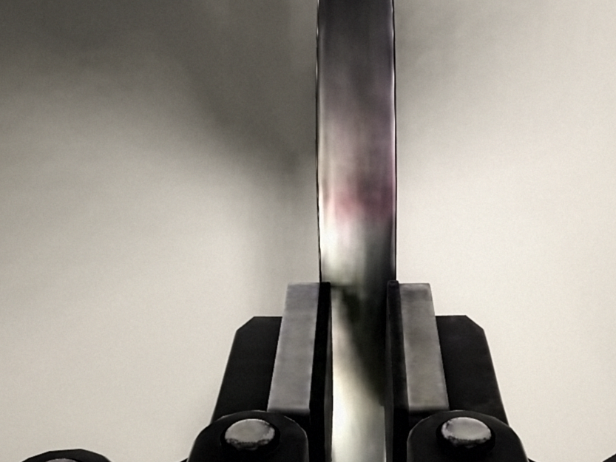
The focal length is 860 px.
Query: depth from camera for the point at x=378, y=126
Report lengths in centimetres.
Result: Roughly 12.0 cm
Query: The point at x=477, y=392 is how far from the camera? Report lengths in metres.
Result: Roughly 0.105 m
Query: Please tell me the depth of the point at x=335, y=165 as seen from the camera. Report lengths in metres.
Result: Roughly 0.122 m
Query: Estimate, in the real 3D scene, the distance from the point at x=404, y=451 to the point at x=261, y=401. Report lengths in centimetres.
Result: Roughly 1.9 cm
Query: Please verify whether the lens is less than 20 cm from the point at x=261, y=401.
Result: Yep
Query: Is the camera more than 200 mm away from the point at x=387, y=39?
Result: Nope
